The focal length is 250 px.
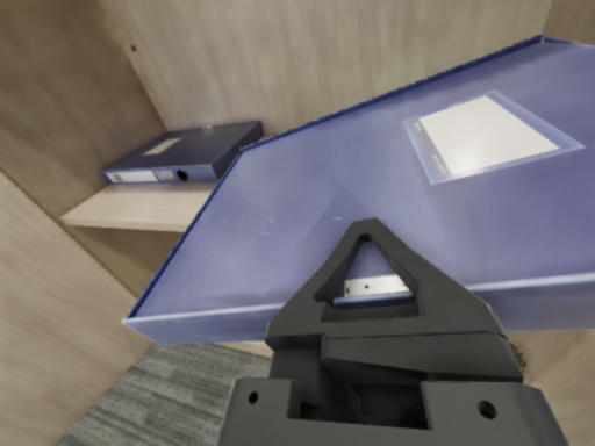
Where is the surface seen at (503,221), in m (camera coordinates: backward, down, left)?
(-0.104, -0.001, -0.087)

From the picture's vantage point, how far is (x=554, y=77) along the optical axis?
0.161m

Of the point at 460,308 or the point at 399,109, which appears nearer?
the point at 460,308

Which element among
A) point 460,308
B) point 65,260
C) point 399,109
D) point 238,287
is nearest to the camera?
point 460,308

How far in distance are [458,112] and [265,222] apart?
0.537ft

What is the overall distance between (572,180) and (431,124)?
9.8 centimetres

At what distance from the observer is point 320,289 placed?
95 mm

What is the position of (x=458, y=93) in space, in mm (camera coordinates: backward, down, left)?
(-205, -107, -133)

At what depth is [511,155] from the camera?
0.425ft

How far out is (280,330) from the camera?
0.080 meters

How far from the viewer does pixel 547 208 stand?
3.95 inches

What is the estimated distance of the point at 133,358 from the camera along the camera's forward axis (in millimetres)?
688

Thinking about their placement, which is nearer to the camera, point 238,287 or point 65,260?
point 238,287

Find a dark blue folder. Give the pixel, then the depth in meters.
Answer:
(179, 156), 0.534 meters

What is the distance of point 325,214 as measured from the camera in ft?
0.516

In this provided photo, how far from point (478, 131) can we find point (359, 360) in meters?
0.163

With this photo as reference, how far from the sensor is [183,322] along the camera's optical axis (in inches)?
5.50

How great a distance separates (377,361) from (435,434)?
0.074ft
